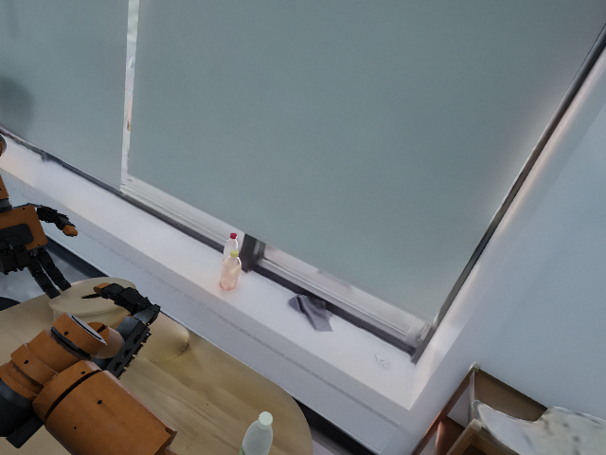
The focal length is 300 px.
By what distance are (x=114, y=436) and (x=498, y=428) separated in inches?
32.62

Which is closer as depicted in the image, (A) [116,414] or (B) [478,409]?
(A) [116,414]

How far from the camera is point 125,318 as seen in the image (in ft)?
2.03

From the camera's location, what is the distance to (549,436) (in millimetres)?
751

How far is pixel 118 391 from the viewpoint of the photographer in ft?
1.33

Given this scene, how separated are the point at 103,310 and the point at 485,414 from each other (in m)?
1.09

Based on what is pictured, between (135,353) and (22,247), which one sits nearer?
(135,353)

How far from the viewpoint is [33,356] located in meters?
0.39

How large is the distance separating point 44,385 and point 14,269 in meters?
0.60

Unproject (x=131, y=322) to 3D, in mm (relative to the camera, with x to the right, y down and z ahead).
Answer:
(-351, 194, 619)

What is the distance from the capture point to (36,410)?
385 mm

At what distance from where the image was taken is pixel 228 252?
1.47m

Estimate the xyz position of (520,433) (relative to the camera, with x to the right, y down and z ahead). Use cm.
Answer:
(53.5, 50.7, 74.5)

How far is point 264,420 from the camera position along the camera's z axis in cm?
63.7

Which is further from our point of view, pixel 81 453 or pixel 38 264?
pixel 38 264

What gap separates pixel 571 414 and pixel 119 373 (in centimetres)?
114.0

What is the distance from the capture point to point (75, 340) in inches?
16.47
